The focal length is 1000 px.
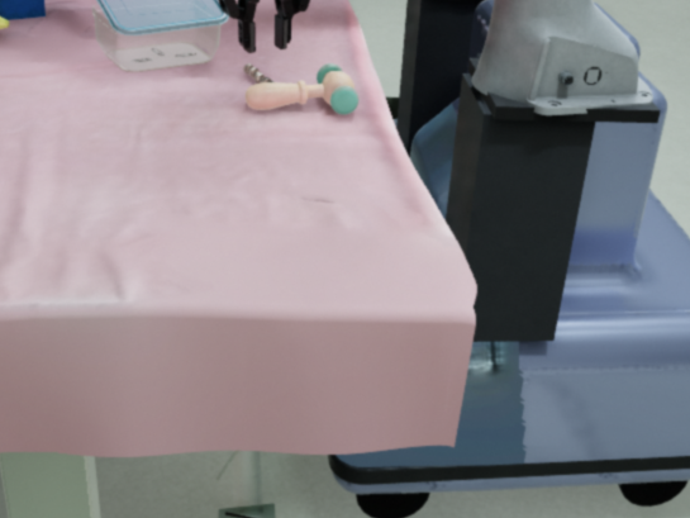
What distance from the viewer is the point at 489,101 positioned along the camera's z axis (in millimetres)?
1205

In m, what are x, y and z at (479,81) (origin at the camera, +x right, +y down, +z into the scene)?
(0.165, -0.218, 1.228)

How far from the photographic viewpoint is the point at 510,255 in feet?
4.245

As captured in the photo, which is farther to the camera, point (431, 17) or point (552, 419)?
point (431, 17)

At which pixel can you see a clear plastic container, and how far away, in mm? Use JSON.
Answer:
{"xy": [137, 51], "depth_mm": 1215}

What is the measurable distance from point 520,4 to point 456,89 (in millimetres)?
552

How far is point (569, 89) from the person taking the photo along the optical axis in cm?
119.0

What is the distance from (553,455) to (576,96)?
0.566 metres

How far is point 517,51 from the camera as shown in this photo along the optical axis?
117.4cm

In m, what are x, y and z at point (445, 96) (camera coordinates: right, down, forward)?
(0.171, -0.278, 1.711)

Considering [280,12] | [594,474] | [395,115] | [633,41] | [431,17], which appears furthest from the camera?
[395,115]

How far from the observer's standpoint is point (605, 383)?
55.90 inches

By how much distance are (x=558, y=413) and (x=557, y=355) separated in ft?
0.322

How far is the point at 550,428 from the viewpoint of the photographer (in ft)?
4.765

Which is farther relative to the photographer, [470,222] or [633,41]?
[633,41]

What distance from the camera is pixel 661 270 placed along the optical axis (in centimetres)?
159.9

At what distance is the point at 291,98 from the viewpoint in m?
1.151

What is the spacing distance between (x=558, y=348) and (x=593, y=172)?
10.52 inches
